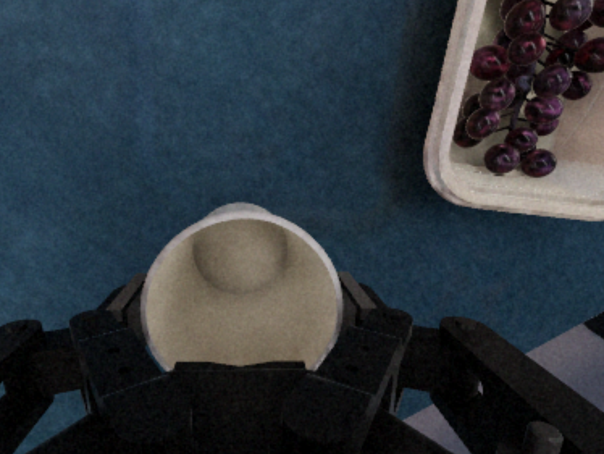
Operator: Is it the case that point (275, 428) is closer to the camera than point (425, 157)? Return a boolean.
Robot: true
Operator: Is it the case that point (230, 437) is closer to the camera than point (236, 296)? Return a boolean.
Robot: true
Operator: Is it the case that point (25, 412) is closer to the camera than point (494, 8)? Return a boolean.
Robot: true
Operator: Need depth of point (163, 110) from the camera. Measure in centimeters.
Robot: 22.6 cm
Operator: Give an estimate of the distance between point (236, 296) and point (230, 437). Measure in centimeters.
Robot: 14.4 cm
